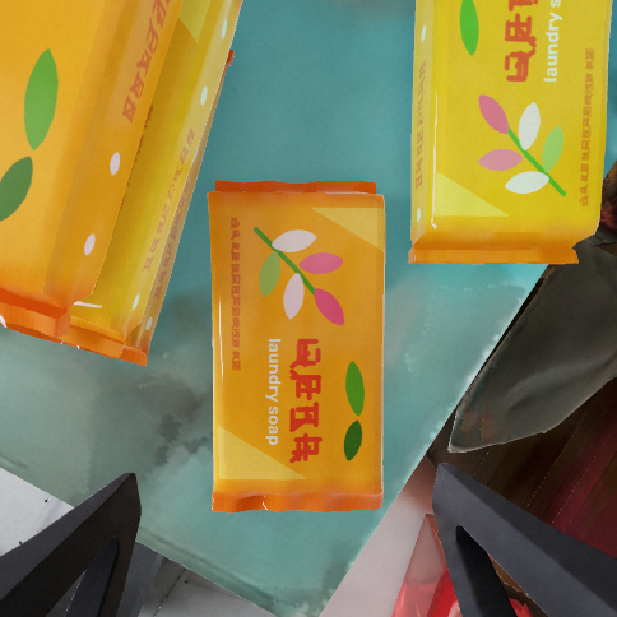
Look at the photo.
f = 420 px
**So which is further, the point at (172, 185) or the point at (306, 421)?**
the point at (306, 421)

**is the point at (153, 589) more distant from the lens than the point at (312, 216)**
yep

**Compare the depth of the point at (491, 58) and the point at (198, 46). Which is farther?**
the point at (491, 58)

**So how far is the point at (491, 58) from the orange soap package near (318, 286)?**
approx. 98 mm

**camera to the orange soap package near (318, 286) distance pls**
approx. 150 mm

**How much distance separates the camera from the point at (553, 22)?**
approx. 152 mm

**The point at (312, 216) to the point at (553, 22), how far?**
approx. 106 mm

